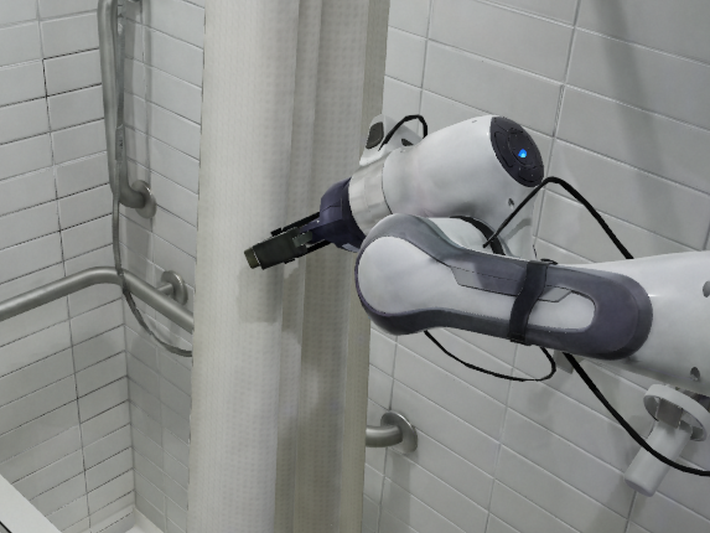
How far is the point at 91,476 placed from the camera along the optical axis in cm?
237.6

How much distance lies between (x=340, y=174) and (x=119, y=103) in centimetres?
81.5

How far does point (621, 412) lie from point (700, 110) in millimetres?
446

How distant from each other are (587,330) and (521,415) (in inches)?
31.72

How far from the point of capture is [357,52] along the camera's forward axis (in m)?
1.049

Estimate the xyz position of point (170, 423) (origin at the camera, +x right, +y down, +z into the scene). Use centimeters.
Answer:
(-43.5, 36.9, 225.4)

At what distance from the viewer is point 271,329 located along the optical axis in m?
1.102

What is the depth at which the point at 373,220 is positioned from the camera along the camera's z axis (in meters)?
0.896

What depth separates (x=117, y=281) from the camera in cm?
204.2

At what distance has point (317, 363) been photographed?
1254 millimetres

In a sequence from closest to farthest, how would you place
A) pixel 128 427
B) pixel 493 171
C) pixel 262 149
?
pixel 493 171 → pixel 262 149 → pixel 128 427

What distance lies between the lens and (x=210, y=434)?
1204 millimetres

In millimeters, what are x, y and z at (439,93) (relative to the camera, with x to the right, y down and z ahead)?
(121, -247, 1357)

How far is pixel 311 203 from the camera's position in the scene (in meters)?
1.140

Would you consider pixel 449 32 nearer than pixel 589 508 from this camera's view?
Yes

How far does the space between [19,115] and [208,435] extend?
93.0 cm

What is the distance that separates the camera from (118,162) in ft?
6.105

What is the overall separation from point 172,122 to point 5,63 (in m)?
0.318

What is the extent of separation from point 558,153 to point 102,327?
131.5 centimetres

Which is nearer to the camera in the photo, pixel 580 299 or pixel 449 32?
pixel 580 299

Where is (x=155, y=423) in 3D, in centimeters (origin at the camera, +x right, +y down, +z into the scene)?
(-48.0, 37.8, 230.6)

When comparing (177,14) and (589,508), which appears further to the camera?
(177,14)

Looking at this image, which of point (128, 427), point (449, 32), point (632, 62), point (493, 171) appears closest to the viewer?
point (493, 171)
